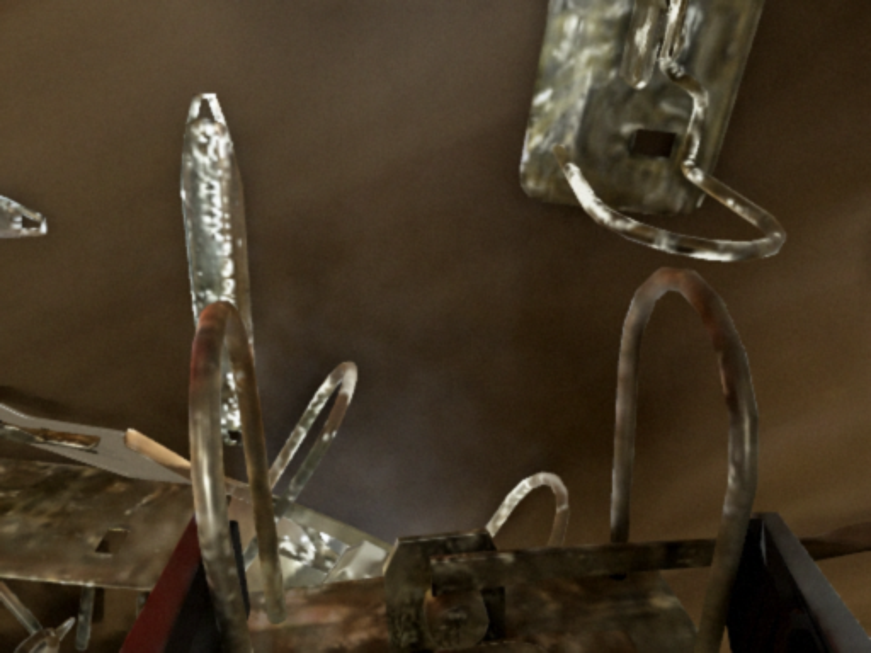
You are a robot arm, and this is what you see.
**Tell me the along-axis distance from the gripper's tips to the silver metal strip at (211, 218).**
around 0.121 metres

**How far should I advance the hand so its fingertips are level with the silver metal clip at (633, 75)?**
around 0.105 metres

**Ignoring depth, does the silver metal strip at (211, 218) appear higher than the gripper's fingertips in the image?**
yes

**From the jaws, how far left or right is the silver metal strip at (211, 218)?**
0.074 metres left

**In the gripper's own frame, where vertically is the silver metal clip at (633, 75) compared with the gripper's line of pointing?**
0.062 metres up

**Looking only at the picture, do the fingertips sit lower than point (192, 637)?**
no

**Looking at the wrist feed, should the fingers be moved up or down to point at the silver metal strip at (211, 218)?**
up

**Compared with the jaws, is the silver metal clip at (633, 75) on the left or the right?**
right

